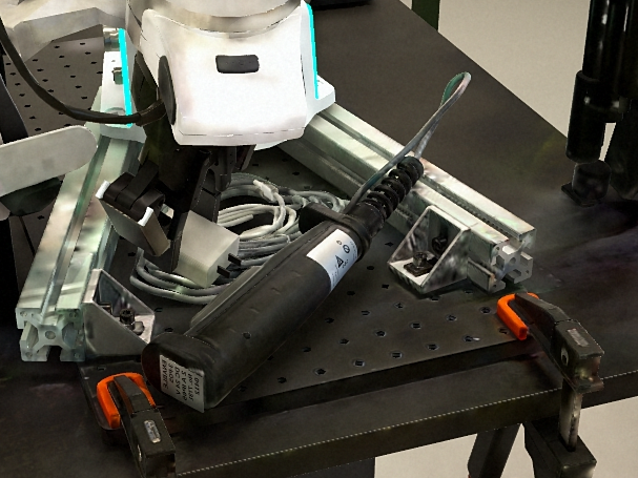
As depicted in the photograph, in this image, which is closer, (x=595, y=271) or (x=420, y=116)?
(x=595, y=271)

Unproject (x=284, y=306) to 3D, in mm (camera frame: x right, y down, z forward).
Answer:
(-21, 41, 791)

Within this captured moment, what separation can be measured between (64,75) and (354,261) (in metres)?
0.459

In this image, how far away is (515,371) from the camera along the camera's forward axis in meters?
0.827

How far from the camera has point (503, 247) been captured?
880mm

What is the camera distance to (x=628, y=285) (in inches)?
36.03

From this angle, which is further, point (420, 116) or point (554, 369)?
point (420, 116)

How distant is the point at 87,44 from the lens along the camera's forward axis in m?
1.260

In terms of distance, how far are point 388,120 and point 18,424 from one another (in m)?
0.488

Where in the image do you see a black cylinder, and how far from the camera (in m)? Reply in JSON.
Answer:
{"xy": [311, 261], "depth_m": 0.823}

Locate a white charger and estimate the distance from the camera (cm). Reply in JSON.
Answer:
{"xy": [200, 256], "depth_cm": 79.6}

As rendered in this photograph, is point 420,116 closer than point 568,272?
No

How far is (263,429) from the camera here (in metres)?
0.775

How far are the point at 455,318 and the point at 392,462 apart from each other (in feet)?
3.505

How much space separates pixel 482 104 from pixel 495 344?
1.280 ft

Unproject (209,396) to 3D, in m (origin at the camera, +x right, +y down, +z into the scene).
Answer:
(-0.063, 0.091, 0.757)

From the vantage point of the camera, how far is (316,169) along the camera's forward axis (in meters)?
1.022

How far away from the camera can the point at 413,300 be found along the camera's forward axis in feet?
2.866

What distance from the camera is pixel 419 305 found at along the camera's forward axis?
0.869 meters
